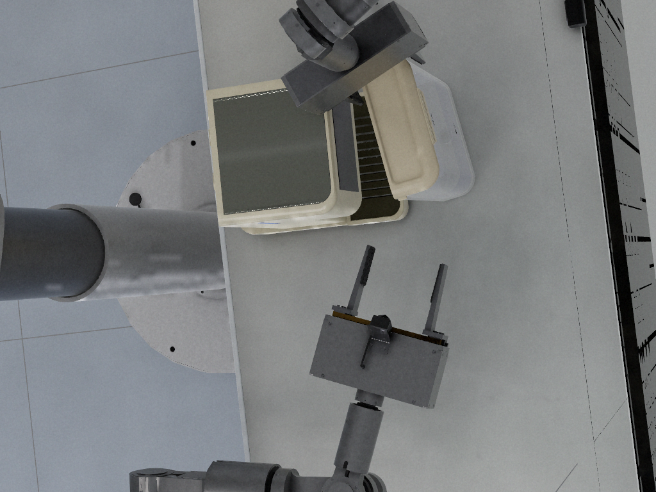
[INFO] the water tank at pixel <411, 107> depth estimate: 1.6 meters
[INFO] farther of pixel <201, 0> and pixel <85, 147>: pixel <85, 147>
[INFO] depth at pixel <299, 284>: 1.9 meters
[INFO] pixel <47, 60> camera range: 3.0 meters
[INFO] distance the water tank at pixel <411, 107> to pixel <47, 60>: 1.6 meters
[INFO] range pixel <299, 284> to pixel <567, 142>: 0.5 meters
